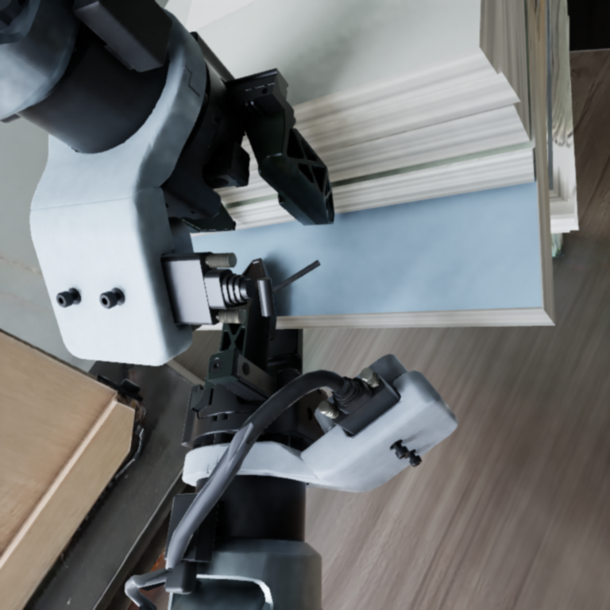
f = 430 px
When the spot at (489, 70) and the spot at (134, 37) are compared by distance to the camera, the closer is the spot at (134, 37).
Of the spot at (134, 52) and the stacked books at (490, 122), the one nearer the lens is the spot at (134, 52).
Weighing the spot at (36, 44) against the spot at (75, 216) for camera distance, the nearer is the spot at (36, 44).
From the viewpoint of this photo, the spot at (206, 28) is 0.28 m away.
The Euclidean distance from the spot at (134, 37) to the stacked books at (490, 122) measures 0.14 m.
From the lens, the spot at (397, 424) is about 0.15 m away.
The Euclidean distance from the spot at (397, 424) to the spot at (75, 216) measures 0.13 m.
